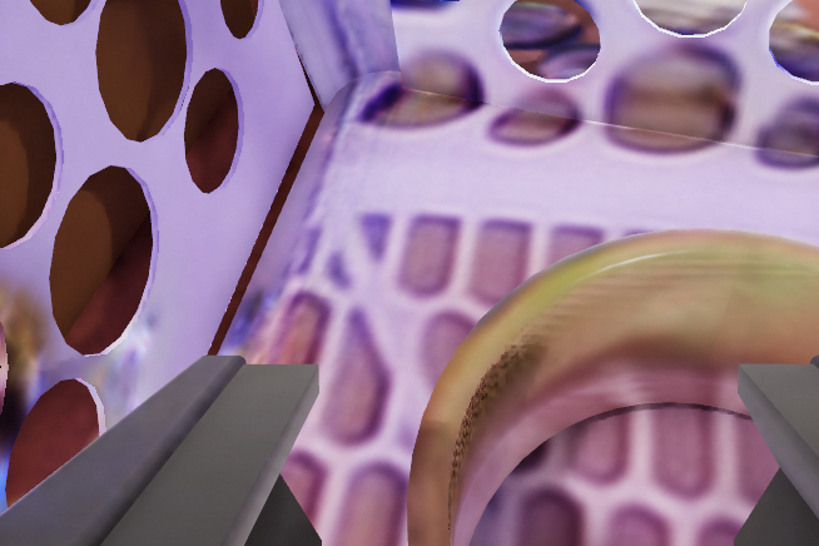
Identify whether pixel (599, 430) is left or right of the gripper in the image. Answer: right
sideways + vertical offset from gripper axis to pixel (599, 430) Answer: 0.017 m to the right, then 0.025 m down
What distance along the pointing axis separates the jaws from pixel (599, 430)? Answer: 0.077 m
